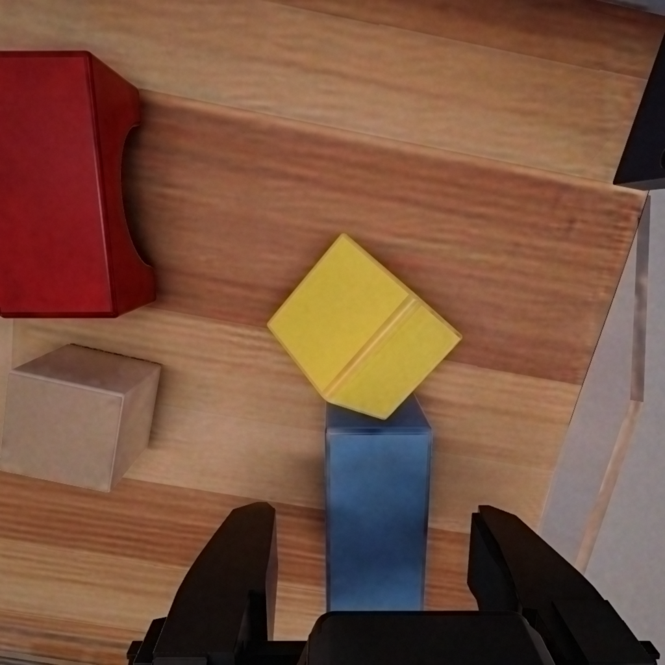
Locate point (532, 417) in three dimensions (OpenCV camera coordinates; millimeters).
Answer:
(66, 28, 156)

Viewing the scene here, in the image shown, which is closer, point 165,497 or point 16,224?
point 16,224

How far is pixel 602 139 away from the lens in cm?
13.7

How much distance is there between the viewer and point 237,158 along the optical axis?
0.450 ft

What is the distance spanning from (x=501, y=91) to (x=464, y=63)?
0.043 ft

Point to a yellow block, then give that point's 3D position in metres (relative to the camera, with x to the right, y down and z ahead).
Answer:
(363,303), at (0.007, -0.006, 0.102)

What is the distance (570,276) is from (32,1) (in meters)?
0.17

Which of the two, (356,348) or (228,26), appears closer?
(356,348)

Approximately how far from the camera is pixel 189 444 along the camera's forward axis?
6.19 inches

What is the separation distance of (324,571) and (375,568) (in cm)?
4.1

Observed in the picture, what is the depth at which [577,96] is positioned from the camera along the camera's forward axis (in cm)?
13.4

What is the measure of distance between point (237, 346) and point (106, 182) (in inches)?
2.35

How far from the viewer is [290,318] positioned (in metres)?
0.11

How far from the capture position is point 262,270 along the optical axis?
0.14 metres

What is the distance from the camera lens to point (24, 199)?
0.364 feet

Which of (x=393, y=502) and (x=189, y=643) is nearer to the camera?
(x=189, y=643)

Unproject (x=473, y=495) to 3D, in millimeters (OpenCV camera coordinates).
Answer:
(48, 56, 162)

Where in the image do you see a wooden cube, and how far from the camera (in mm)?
(51, 412), 123 mm

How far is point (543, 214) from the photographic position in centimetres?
14.1
